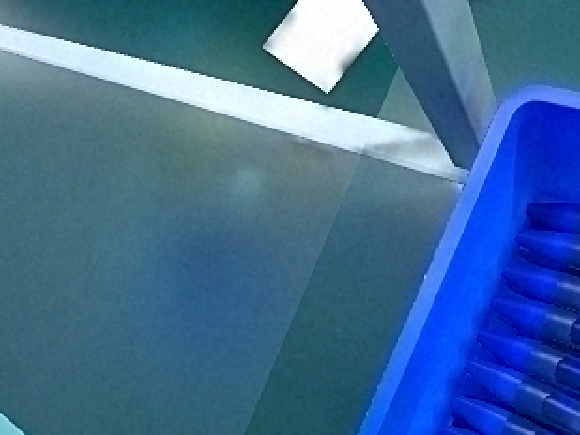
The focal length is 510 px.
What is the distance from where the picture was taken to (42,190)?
0.749m

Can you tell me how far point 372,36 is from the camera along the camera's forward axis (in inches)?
21.41

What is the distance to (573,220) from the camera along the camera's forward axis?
0.316m

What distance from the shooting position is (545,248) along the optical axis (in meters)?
0.324

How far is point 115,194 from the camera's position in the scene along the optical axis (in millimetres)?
677

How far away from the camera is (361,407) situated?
17.55 inches

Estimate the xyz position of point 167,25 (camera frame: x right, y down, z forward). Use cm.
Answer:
(-14.8, -25.1, 71.4)

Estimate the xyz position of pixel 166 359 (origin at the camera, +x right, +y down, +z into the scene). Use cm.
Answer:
(-12.4, 15.5, 56.9)

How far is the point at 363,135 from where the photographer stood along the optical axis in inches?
20.36

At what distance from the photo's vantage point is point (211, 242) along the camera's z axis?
58.1cm

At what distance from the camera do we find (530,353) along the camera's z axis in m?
0.306
